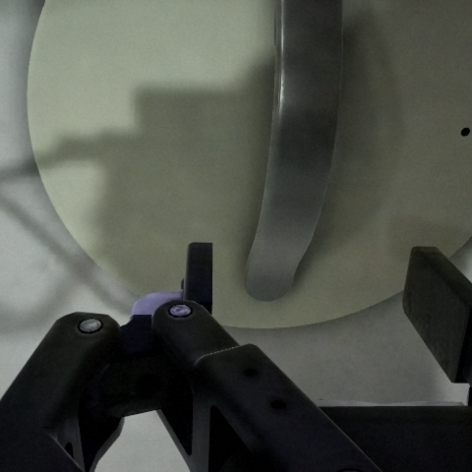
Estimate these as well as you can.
How far in front of the end effector tip, along its axis, is the spot at [43, 116]?
A. 45 mm
B. 21 mm
C. 31 mm
D. 65 mm
D
how much left or right till im lined up with the spot at [417, 0]
A. 45 mm right
B. 45 mm left
A
Say the move that gets the fingers lined up with the spot at [43, 116].
A. 93 mm left, 32 mm down
B. 93 mm right, 32 mm up
C. 93 mm left, 32 mm up
D. 93 mm right, 32 mm down
C
How far laterally do the gripper fingers have to travel to be aligned with the spot at [470, 264]?
A. 102 mm right
B. 102 mm left
A
